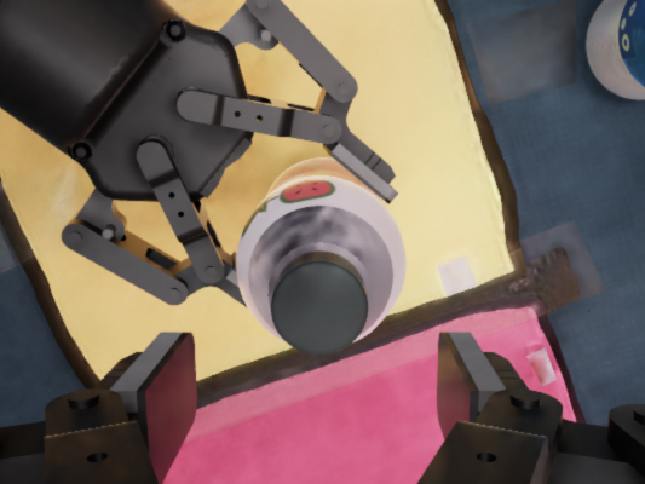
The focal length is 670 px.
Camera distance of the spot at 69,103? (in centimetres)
It's about 25.0 centimetres away.
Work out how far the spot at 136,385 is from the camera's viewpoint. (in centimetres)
Roughly 12.3 centimetres from the viewpoint.
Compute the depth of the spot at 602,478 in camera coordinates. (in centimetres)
Looks like 10.3 centimetres.
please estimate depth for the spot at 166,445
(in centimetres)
13.4 centimetres, roughly.
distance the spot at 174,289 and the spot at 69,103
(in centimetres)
They're about 9.2 centimetres apart.
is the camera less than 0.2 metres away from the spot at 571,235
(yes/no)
no
